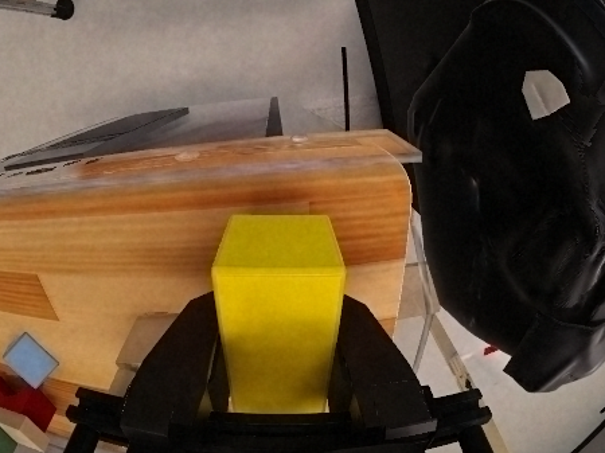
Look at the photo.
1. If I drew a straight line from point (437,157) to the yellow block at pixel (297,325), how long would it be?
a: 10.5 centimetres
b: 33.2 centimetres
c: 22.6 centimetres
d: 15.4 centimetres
b
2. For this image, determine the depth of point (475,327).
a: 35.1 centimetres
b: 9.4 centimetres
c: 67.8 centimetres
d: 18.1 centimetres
a
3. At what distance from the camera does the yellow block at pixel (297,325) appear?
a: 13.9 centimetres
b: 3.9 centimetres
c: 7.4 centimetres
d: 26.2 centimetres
c
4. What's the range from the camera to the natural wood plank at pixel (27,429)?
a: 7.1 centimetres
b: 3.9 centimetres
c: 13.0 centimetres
c
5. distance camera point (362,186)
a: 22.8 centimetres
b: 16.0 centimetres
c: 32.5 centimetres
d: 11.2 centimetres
d
